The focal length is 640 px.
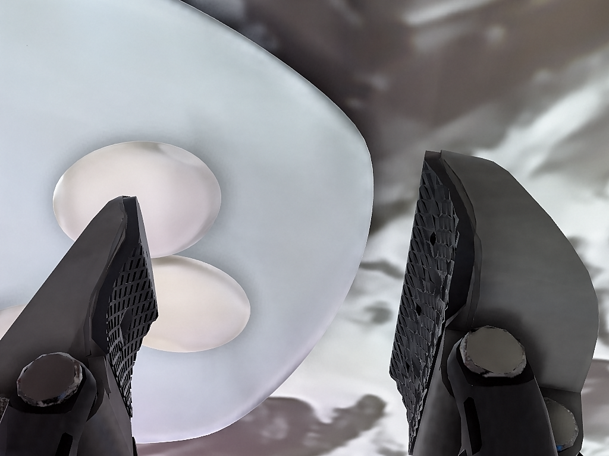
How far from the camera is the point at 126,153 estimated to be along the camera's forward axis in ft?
0.495

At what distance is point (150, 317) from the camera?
0.122 meters

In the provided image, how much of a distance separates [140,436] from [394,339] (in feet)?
0.488

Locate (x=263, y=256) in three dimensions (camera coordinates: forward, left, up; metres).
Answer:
(0.192, 0.012, -0.008)

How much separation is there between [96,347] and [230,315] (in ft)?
0.343

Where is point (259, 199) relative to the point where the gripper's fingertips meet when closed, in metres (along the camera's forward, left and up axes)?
(0.043, 0.007, 0.003)

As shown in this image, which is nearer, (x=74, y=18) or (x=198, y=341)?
(x=74, y=18)

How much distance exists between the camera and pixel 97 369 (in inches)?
3.54

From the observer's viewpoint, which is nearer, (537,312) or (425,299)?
(537,312)

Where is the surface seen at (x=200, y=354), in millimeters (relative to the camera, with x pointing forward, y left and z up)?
(224, 36, -44)

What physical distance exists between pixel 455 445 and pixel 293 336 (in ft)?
0.420

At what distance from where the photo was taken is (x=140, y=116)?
0.509 ft

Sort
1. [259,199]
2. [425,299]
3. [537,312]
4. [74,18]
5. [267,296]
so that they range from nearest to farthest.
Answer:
[537,312] < [425,299] < [74,18] < [259,199] < [267,296]

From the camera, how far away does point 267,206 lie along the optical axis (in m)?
0.177

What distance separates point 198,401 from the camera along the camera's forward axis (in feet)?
0.776

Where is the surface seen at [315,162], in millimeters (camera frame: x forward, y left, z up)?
(160, -3, 16)

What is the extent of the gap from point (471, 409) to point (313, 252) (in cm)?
11.2

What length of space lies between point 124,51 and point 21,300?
0.101 meters

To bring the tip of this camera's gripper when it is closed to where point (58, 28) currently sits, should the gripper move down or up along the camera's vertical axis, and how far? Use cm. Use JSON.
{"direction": "up", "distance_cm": 3.7}

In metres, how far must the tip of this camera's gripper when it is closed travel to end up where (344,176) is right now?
0.033

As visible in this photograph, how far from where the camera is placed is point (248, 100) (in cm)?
14.6

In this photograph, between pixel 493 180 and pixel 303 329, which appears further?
pixel 303 329

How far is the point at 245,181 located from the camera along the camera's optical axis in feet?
0.562

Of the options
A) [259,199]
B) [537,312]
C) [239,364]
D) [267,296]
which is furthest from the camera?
[239,364]

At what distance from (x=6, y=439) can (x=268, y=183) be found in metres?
0.105

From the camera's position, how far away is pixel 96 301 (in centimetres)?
10.2

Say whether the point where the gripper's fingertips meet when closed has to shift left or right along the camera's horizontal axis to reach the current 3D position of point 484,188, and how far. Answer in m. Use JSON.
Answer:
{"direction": "right", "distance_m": 0.031}
